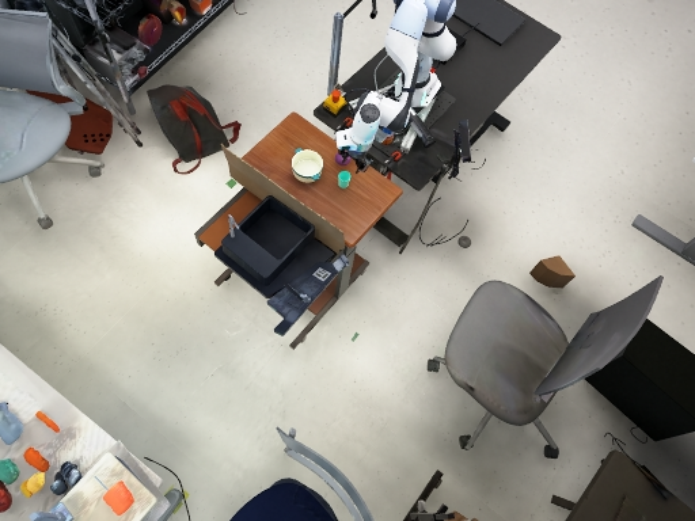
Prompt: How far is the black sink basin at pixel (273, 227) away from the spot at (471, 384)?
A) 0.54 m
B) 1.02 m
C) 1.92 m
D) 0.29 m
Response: B

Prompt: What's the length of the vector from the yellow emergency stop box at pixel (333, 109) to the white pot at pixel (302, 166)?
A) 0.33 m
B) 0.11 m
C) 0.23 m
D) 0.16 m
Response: A

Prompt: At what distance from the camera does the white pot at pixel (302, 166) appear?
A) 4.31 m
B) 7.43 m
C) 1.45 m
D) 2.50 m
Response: D

